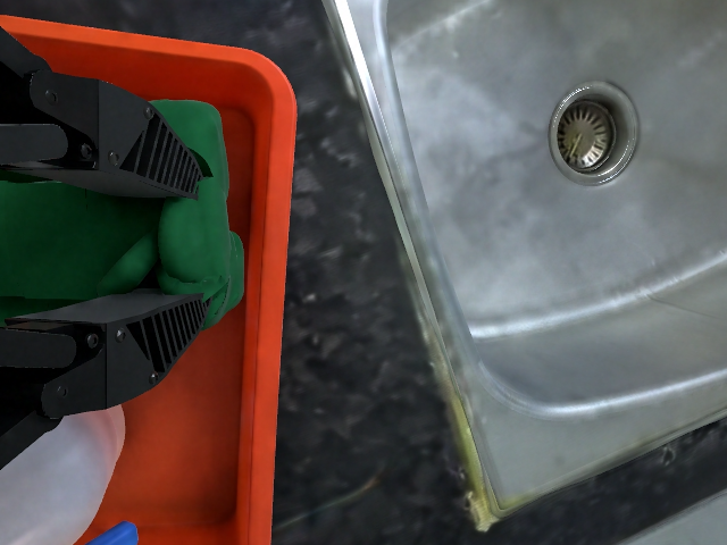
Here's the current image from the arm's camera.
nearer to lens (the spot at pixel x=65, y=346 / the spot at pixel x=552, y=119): The spot at pixel x=65, y=346.
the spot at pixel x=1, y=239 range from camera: 17.6 centimetres.
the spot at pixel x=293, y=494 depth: 32.2 centimetres.
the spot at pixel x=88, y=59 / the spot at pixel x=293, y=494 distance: 27.9 centimetres.
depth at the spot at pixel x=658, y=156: 56.9 centimetres.
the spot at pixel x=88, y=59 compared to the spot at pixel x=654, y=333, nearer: The spot at pixel x=88, y=59.
